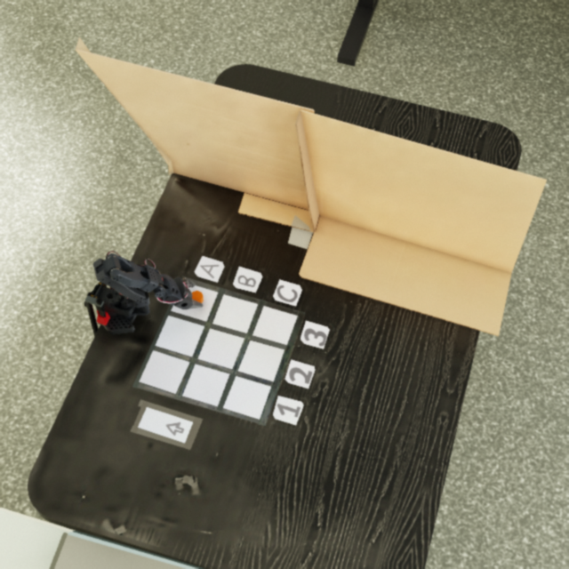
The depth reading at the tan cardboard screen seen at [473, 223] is 245 cm.
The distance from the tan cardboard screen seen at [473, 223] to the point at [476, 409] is 89 cm.
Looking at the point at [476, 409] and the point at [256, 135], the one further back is the point at [476, 409].
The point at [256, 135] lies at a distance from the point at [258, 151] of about 6 cm.
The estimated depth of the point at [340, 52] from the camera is 394 cm.
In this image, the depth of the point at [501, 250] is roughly 250 cm.
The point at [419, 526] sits 219 cm from the camera.
